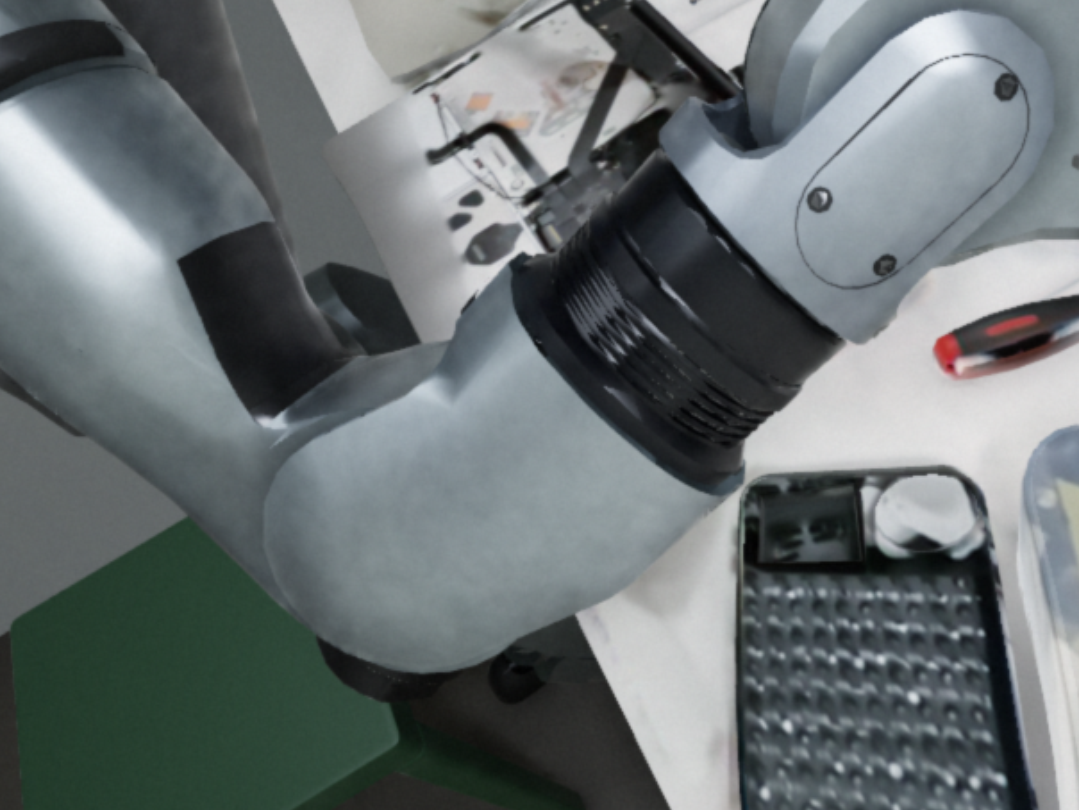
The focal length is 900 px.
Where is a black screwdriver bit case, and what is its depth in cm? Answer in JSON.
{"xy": [847, 574], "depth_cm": 34.6}
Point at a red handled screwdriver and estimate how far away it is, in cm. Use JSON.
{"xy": [953, 353], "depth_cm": 39.4}
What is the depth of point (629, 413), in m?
0.168
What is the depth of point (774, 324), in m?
0.163
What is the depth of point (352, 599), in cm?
18.9
